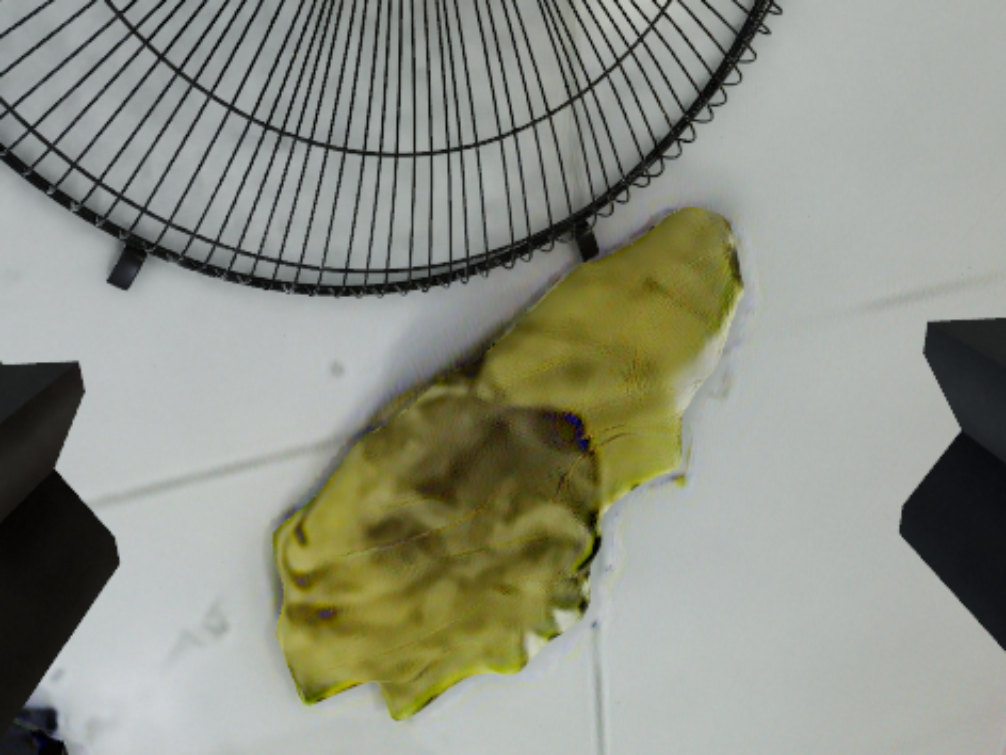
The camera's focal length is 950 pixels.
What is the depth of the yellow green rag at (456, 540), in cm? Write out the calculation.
True size ≈ 30.4 cm
Endpoints: (292, 675), (732, 317)
Size in pixels = sqrt((732 - 292)^2 + (675 - 317)^2) = 567 px
Distance = focal length * true size / size in pixels = 950 * 30.4 / 567 = 50.9 cm
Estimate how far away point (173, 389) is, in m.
0.441
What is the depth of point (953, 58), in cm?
50.6
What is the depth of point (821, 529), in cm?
62.9
